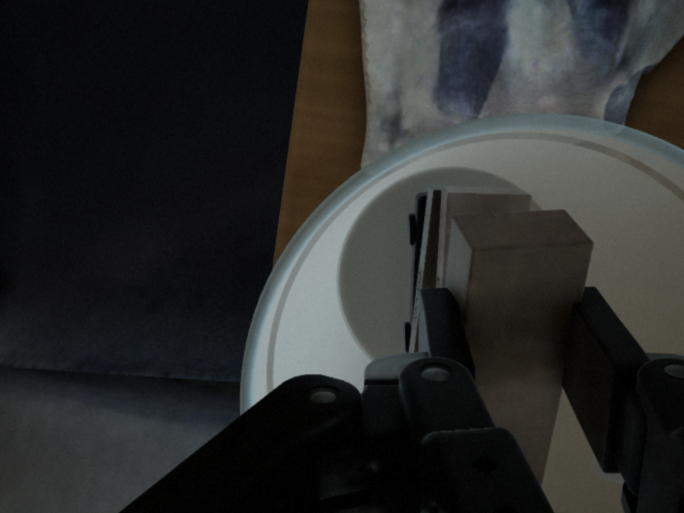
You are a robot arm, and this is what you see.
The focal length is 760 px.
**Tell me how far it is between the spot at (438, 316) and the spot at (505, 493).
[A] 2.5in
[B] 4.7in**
A

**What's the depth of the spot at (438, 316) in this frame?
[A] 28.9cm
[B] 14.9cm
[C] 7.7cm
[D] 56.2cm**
B

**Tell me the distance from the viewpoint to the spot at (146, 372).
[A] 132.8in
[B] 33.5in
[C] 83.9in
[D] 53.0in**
B

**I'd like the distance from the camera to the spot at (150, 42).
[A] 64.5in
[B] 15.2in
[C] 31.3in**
C

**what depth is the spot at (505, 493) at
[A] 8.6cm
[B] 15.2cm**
A

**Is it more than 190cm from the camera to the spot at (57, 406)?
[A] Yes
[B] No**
B

